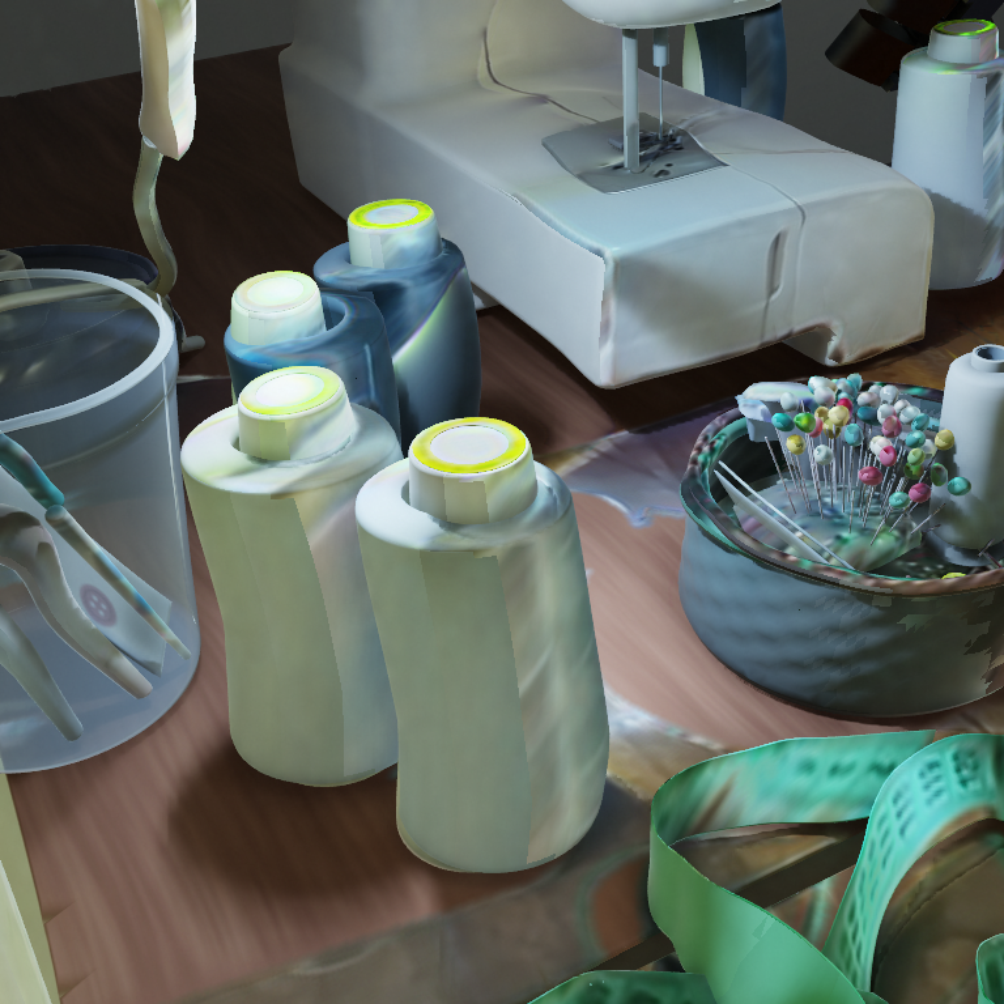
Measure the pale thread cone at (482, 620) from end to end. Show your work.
Actual span: about 11.8 cm
Opposite edges: (455, 419), (516, 871)
Span in pixels = sqrt((516 - 455)^2 + (871 - 419)^2) = 456 px
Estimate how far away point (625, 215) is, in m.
0.51
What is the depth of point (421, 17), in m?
0.65
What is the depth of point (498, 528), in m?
0.30
